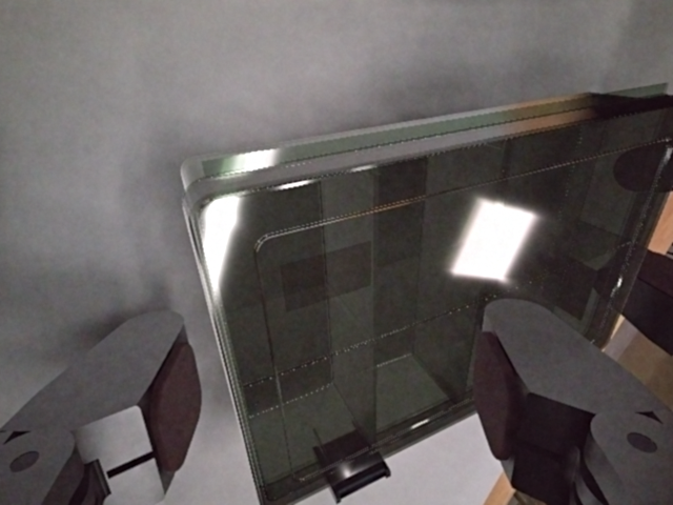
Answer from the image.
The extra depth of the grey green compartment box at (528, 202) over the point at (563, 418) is 0.05 metres.
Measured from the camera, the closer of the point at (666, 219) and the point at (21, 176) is the point at (21, 176).
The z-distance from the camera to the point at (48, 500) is 0.07 metres.
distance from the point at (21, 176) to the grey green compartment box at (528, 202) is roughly 0.16 metres
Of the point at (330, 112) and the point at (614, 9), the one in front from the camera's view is the point at (330, 112).
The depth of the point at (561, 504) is 0.10 metres.
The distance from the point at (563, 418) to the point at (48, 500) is 0.11 metres.
